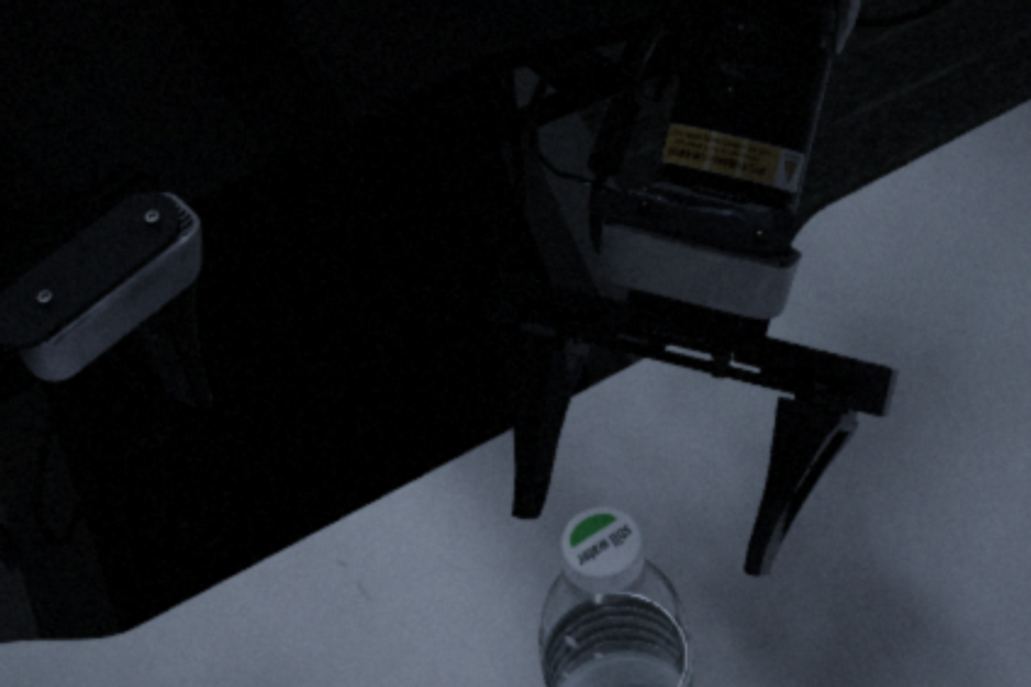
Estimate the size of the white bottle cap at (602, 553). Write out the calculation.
Physical span: about 3.3 cm
Opposite edges: (602, 506), (602, 593)
Span in the image = 593 - 506 = 87 px
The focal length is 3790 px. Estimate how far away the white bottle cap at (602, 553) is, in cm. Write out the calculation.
Distance from the camera = focal length * physical span / span in the image = 3790 * 3.3 / 87 = 143.8 cm
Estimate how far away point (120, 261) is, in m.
1.26
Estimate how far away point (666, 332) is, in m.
1.47
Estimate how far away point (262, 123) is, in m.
1.70
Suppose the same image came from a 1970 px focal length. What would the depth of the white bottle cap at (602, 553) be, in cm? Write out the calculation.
Distance from the camera = focal length * physical span / span in the image = 1970 * 3.3 / 87 = 74.7 cm
